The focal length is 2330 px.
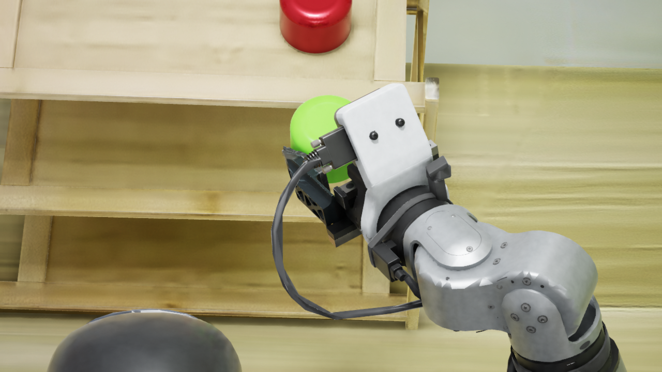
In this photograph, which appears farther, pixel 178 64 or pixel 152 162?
pixel 152 162

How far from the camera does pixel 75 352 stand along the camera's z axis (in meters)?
1.241

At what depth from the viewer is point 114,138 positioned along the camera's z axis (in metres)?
1.789

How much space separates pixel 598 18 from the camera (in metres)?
1.942

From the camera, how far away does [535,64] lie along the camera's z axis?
203.6 centimetres

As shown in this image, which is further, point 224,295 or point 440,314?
point 224,295

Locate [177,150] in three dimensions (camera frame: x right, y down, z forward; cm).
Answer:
(-11.8, -2.7, 178.3)

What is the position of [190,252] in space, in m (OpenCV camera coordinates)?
(-0.114, 0.054, 1.892)

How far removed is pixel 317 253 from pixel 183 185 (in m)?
0.172

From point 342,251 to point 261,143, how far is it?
0.151m

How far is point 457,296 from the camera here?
1.438m

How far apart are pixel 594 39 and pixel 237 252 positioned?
0.361m

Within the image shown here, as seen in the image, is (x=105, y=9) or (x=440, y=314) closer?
(x=440, y=314)

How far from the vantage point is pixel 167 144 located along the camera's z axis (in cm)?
178.6

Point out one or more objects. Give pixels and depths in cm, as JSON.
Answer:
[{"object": "red cylinder", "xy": [296, 37], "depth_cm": 165.1}]

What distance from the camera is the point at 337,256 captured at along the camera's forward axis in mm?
1893

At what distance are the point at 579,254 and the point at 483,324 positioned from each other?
75 millimetres

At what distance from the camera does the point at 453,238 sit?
4.752 feet
